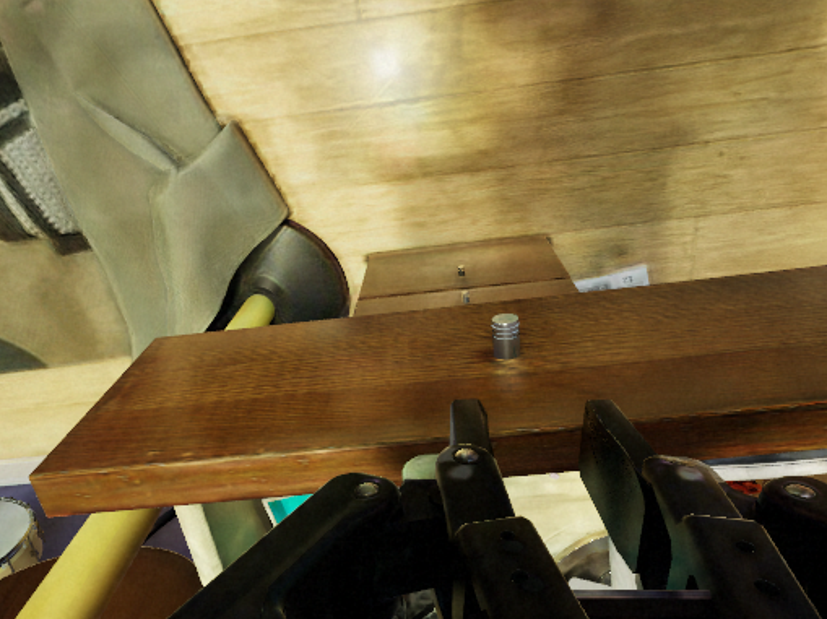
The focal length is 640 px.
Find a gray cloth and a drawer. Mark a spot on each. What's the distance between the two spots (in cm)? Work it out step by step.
Gray cloth: at (173, 190), depth: about 112.1 cm
Drawer: at (507, 267), depth: about 111.8 cm
Gap across the image: about 60.2 cm
Depth gap = 112.1 - 111.8 = 0.3 cm
Distance = sqrt(gap across the image^2 + depth gap^2) = sqrt(60.2^2 + 0.3^2) = 60.2 cm
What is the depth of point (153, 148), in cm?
111.9
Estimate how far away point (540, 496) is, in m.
0.361
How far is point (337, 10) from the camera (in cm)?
110.5
